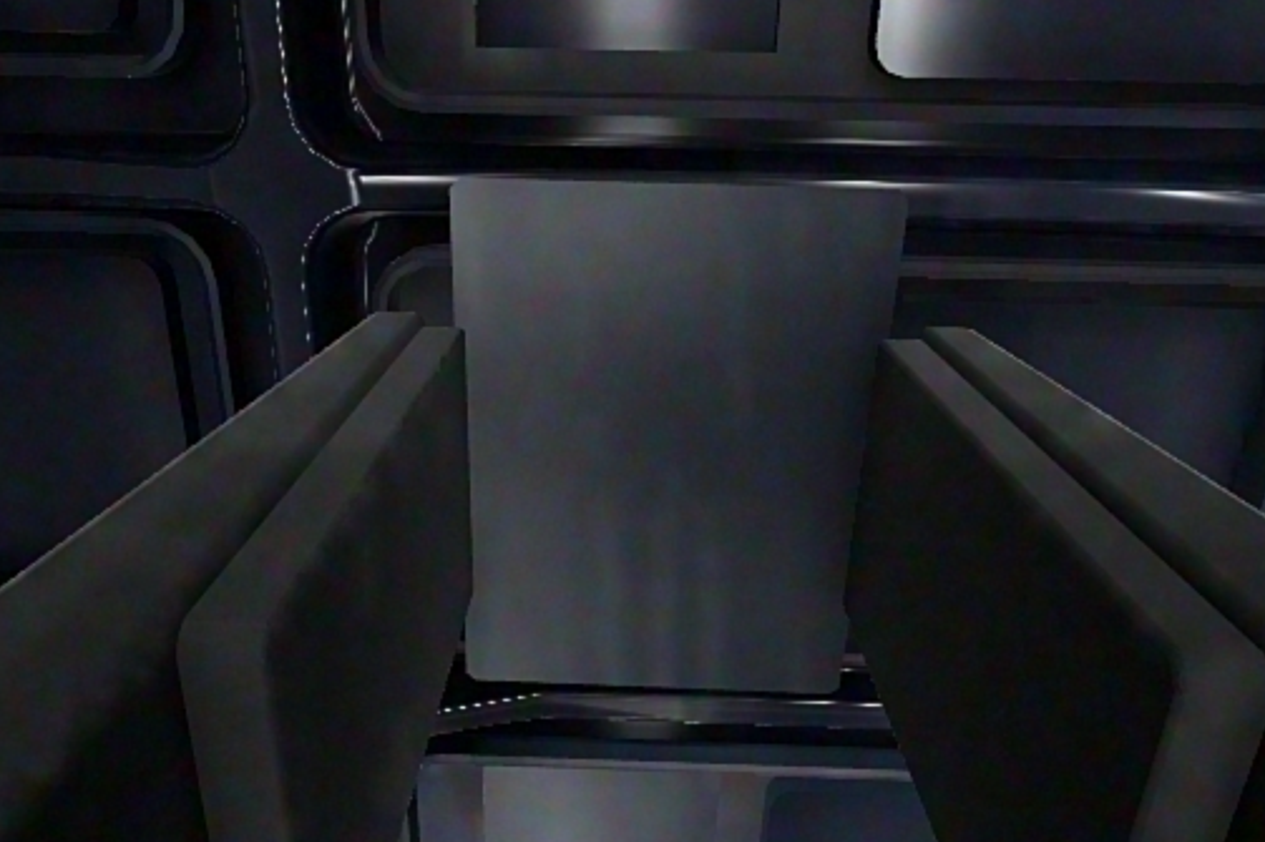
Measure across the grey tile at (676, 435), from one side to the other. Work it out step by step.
Actual size ≈ 3.0 cm
Edges: (468, 430), (864, 441)
Apparent size = √((864 − 468)² + (441 − 430)²) = 396 px
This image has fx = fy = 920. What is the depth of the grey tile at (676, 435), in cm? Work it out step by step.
Distance = focal length × actual size ÷ apparent size = 920 × 3.0 ÷ 396 = 7.0 cm
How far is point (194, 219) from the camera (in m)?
0.101
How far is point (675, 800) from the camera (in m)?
0.124
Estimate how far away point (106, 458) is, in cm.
11.2
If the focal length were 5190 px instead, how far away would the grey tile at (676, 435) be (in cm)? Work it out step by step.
Distance = focal length × actual size ÷ apparent size = 5190 × 3.0 ÷ 396 = 39.3 cm
